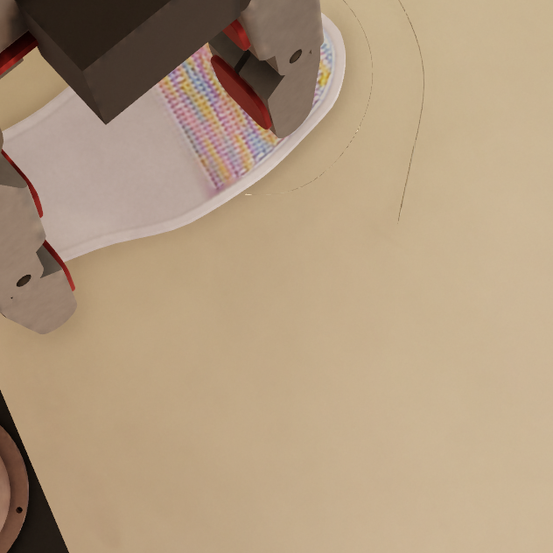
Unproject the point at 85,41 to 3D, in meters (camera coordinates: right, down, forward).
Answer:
(-0.038, -0.047, 0.165)

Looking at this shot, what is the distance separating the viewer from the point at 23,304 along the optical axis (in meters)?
0.285

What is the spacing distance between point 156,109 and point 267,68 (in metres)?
0.075

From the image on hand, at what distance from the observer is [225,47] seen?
310 mm

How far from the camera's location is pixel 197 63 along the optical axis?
1.192 ft

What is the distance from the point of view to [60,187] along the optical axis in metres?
0.351

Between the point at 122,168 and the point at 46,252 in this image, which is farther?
the point at 122,168

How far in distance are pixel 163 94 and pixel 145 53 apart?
0.624 ft

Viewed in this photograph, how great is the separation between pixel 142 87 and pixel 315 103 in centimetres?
19.1

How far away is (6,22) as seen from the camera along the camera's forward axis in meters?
0.172

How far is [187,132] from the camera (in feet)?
1.186

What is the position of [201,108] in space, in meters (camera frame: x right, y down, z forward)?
(-0.033, -0.073, 0.363)

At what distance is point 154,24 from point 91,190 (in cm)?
19.3

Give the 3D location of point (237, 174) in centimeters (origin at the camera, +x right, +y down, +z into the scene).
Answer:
(-1.7, -4.4, 36.3)

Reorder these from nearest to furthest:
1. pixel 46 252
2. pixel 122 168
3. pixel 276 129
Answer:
1. pixel 46 252
2. pixel 276 129
3. pixel 122 168

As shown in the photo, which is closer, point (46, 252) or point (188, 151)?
point (46, 252)

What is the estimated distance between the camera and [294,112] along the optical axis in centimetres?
33.3

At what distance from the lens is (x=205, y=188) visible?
14.21 inches

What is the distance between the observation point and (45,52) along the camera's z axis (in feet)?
0.595

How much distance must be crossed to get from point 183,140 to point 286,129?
49 millimetres

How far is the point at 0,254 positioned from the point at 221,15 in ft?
0.345

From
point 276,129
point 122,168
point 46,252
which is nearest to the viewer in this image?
point 46,252
